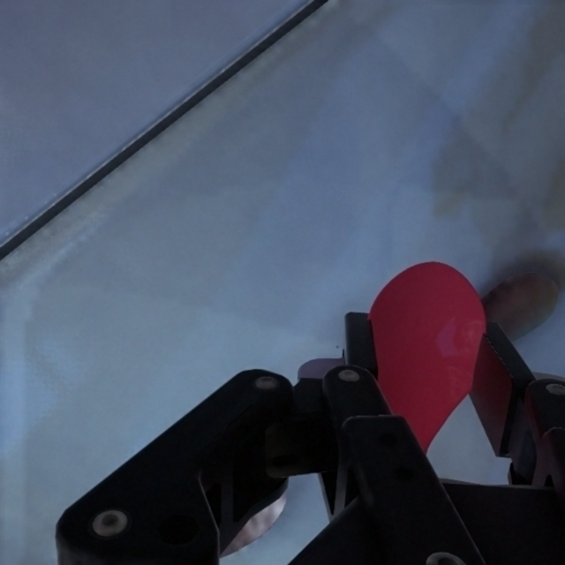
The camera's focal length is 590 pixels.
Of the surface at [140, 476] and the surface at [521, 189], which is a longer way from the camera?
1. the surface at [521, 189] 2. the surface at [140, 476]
1
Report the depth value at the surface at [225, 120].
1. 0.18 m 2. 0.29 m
1
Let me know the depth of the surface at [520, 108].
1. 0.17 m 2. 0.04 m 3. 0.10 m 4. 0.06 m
1
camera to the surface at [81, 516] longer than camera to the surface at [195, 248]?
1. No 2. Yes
1
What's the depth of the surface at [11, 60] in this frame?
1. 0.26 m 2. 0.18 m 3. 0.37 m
2
